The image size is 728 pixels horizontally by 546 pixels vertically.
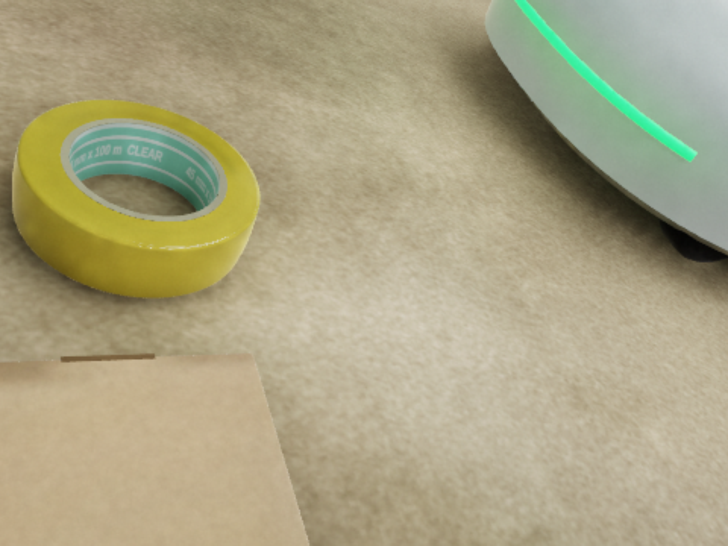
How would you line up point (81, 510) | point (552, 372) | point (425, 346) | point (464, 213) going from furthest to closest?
point (464, 213) → point (552, 372) → point (425, 346) → point (81, 510)

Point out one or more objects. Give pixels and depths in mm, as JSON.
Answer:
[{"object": "yellow tape roll", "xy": [91, 138], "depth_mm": 393}]

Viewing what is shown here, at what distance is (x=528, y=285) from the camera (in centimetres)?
52.3

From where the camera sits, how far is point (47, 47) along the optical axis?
49.5cm

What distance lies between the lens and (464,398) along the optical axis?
1.345 feet

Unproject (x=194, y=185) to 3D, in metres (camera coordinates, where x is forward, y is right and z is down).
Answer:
(0.426, -0.104, -0.053)

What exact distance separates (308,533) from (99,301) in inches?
6.18

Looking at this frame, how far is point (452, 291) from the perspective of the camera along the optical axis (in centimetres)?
48.0

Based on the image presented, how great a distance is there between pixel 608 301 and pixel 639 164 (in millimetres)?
128

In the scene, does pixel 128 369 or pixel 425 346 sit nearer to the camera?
pixel 128 369

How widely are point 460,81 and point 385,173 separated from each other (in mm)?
258

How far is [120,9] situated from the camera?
57.3 cm

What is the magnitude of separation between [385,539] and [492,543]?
5.9 cm

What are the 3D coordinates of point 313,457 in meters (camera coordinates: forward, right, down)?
(0.339, -0.025, 0.090)

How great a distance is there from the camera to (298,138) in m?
0.541

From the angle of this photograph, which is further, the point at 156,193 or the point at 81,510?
the point at 156,193

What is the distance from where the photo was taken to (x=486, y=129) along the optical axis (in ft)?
2.283

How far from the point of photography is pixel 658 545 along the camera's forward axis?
38.7cm
